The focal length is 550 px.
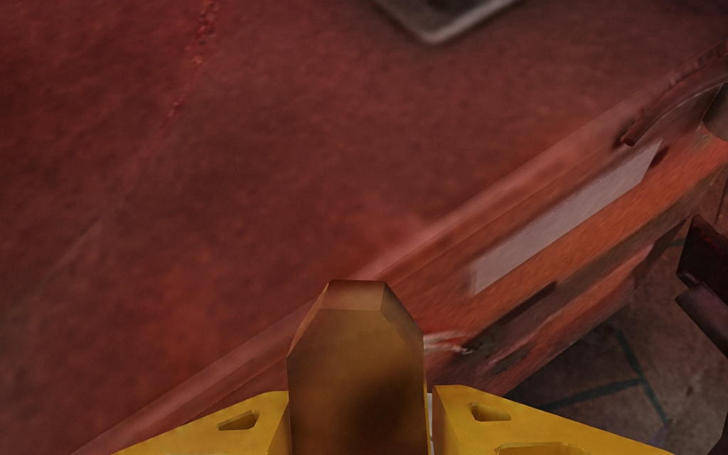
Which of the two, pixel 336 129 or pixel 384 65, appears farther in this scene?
pixel 384 65

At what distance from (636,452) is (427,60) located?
0.882 ft

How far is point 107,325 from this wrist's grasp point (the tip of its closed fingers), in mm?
189

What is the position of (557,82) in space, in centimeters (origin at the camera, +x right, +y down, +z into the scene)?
(10.1, -7.5, 28.6)

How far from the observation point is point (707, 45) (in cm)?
28.6

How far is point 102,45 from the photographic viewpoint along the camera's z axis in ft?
1.144

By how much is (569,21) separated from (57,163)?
0.967ft

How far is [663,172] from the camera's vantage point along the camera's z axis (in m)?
0.367

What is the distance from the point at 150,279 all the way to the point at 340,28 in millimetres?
183

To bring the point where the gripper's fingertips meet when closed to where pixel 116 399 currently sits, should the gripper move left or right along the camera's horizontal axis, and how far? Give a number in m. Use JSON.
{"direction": "left", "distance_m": 0.102}

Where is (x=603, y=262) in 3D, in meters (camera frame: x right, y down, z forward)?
(0.202, 0.030, 0.460)

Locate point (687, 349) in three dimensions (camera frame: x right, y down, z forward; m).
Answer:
(0.437, 0.165, 0.741)

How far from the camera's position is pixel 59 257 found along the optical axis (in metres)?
0.267

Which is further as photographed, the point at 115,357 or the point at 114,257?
the point at 114,257

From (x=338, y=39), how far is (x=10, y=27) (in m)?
0.231

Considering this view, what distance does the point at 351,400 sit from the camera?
0.079 m

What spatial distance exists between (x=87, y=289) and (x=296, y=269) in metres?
0.099

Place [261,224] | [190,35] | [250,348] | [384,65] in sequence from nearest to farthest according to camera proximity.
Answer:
[250,348] < [261,224] < [384,65] < [190,35]

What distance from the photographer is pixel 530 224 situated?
0.293m

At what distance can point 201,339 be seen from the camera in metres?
0.235

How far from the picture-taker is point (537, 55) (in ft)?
0.976

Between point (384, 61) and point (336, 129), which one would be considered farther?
point (384, 61)

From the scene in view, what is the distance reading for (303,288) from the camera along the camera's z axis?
0.242 meters

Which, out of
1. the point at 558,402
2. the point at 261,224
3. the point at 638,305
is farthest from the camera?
the point at 638,305

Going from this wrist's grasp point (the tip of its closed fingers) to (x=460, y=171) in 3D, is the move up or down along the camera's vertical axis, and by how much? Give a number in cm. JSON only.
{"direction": "up", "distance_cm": 5.8}

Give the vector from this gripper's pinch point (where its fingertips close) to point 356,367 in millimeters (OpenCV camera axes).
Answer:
(-1, -12, -17)

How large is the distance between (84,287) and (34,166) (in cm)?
9.2
